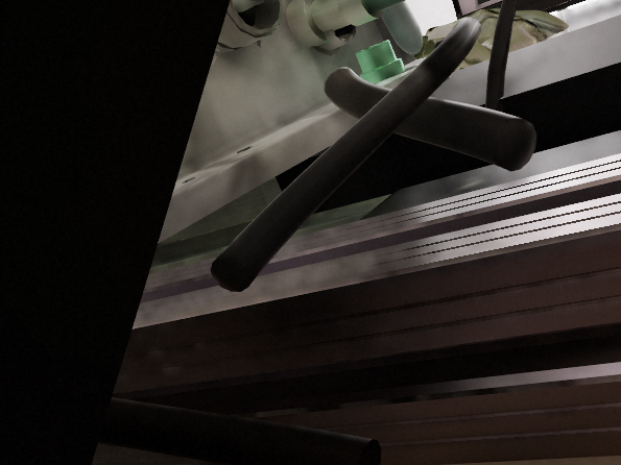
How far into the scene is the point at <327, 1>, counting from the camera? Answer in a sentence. The range from the camera to the point at <327, 1> is 236 millimeters.
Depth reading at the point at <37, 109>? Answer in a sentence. In this image, the depth of the point at <37, 109> is roughly 70 millimeters.
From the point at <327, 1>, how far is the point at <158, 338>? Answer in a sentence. The point at <158, 338> lies at a distance from the point at <327, 1> of about 133 millimeters.
